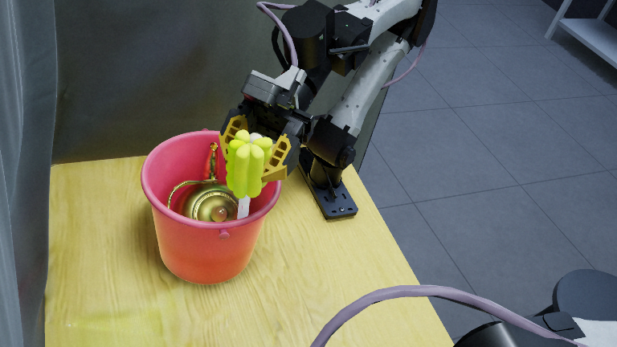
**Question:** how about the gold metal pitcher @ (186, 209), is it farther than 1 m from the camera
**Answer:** nope

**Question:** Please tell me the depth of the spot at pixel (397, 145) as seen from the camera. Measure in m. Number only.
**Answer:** 2.486

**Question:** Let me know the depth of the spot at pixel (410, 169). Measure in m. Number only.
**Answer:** 2.372

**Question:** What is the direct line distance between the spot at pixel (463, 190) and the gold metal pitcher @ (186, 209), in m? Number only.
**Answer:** 1.760

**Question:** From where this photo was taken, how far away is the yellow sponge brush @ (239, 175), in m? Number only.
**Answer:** 0.643

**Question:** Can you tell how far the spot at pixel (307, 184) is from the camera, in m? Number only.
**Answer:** 1.077

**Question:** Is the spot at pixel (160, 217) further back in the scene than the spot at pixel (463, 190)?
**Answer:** nope

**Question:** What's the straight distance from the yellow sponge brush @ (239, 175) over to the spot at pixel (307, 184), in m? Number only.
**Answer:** 0.442

